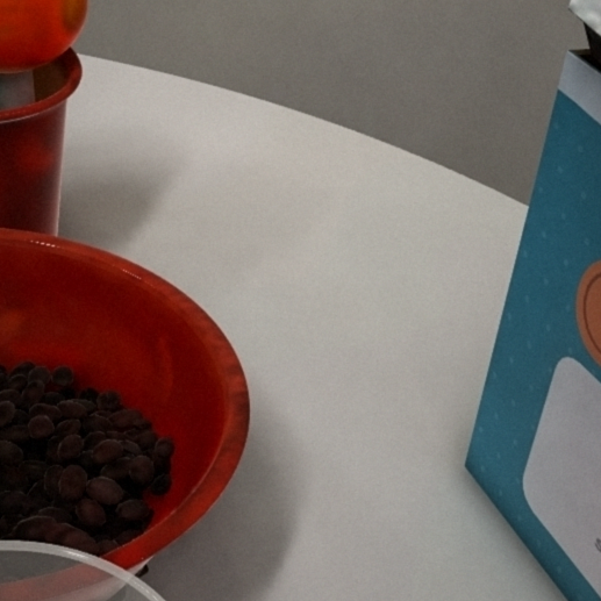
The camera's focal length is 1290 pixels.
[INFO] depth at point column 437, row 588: 0.404 metres
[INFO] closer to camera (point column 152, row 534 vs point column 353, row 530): point column 152, row 534
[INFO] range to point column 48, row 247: 0.424 metres
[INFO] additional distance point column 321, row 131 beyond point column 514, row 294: 0.232 metres
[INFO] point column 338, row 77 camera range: 0.872 metres
